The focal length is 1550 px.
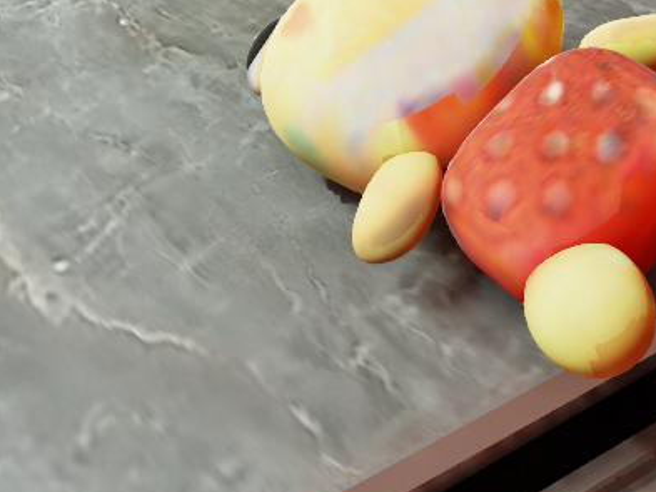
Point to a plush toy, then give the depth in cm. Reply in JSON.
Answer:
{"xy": [591, 164], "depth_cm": 48.6}

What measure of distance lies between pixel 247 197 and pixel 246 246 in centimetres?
2.5

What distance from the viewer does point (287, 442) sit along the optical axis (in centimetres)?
49.1

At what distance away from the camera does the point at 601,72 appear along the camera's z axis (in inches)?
19.79

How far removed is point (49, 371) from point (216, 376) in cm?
5.6

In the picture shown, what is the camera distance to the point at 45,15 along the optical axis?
25.97 inches

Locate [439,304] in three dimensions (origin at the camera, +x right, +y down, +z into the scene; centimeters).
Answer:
(3.8, 2.0, 52.9)

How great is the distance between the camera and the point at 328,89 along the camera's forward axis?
527mm

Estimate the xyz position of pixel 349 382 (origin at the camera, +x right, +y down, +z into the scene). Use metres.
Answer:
(0.007, 0.045, 0.507)

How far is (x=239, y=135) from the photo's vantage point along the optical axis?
0.598 meters

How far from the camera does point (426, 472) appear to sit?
496 mm

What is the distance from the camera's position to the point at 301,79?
533 mm

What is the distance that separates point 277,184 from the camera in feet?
1.894

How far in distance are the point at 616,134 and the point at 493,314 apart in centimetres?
7.7

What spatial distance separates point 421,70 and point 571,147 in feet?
0.196
